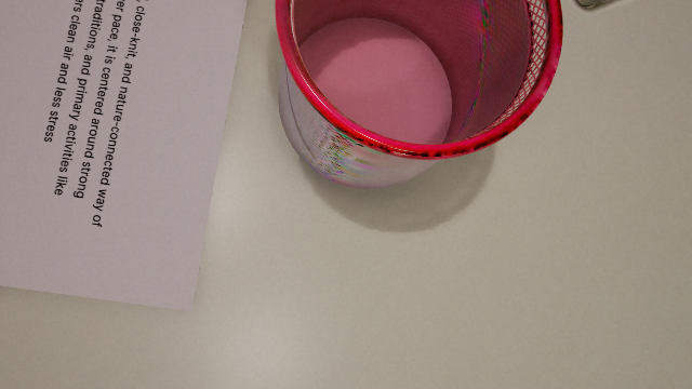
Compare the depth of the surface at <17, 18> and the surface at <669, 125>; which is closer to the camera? the surface at <17, 18>
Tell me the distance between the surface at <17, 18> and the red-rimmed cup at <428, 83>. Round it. 7 inches
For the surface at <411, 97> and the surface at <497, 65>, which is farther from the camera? the surface at <411, 97>
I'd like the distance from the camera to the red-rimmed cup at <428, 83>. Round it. 11 inches
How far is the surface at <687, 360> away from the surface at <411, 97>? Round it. 7 inches
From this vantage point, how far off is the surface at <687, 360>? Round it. 11 inches
